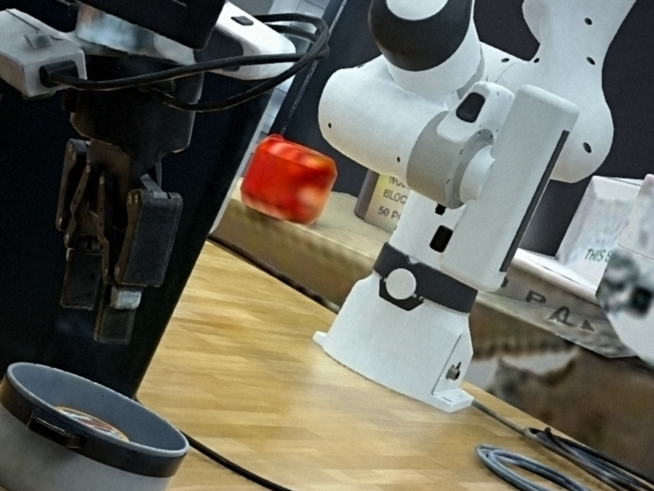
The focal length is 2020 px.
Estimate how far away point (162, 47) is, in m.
1.187
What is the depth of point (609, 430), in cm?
259.7
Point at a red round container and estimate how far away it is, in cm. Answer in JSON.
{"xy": [300, 193], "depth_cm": 277.1}
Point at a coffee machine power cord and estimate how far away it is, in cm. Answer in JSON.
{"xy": [270, 486], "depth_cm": 153.5}
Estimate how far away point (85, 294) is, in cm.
129.9
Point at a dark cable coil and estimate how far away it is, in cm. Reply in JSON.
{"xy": [586, 464], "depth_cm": 223.6}
